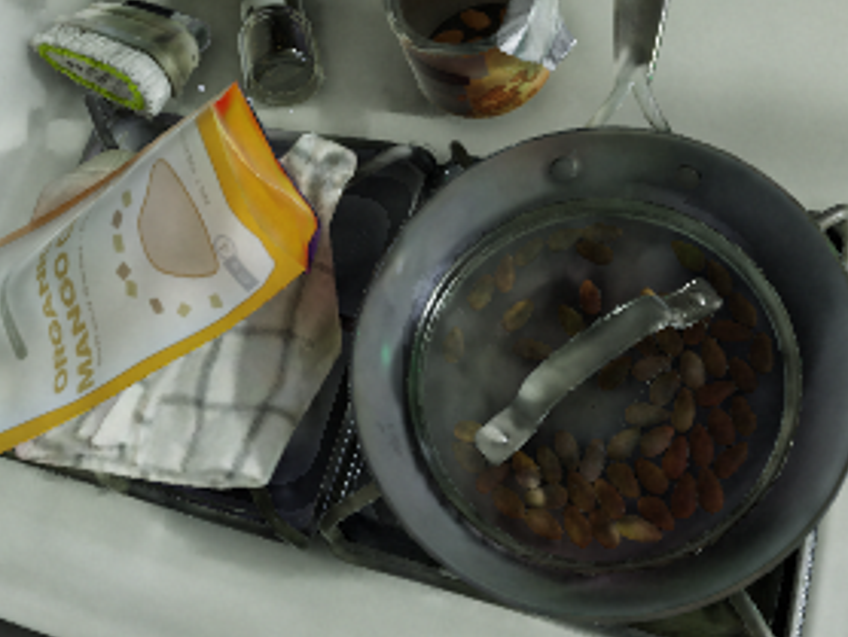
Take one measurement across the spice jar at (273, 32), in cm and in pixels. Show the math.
True span ≈ 4.2 cm
Edges: (238, 38), (310, 26)
Span in pixels = √((310 - 238)² + (38 - 26)²) = 73 px
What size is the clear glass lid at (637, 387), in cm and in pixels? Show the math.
True span ≈ 16.7 cm
Edges: (408, 387), (802, 387)
Span in pixels = 802 - 408 = 394 px
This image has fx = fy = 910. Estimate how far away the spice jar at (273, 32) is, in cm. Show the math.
Depth = focal length × true span / span in pixels = 910 × 4.2 / 73 = 52.4 cm
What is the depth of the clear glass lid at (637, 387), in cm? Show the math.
Depth = focal length × true span / span in pixels = 910 × 16.7 / 394 = 38.6 cm
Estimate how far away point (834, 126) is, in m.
0.471
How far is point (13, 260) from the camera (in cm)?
44.5
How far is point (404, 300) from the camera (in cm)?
41.3
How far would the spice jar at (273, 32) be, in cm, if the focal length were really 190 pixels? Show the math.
Depth = focal length × true span / span in pixels = 190 × 4.2 / 73 = 10.9 cm
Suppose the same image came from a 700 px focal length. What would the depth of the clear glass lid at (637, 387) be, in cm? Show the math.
Depth = focal length × true span / span in pixels = 700 × 16.7 / 394 = 29.7 cm
